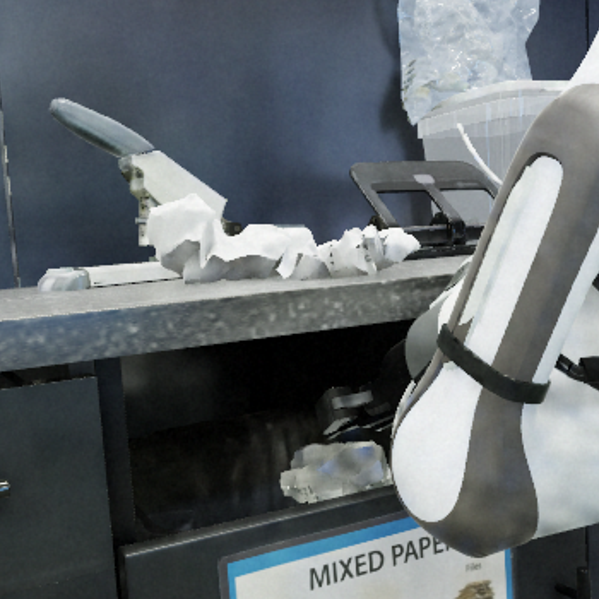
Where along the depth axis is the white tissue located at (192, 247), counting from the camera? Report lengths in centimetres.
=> 74.5 cm
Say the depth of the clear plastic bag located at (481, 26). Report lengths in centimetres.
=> 128.3 cm
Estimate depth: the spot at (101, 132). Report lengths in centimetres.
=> 88.9 cm
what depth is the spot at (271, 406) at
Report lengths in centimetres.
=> 127.7 cm
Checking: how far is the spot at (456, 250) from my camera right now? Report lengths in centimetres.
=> 106.2 cm
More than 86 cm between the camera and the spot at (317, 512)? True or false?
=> false
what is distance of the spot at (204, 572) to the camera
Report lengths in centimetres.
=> 56.6 cm
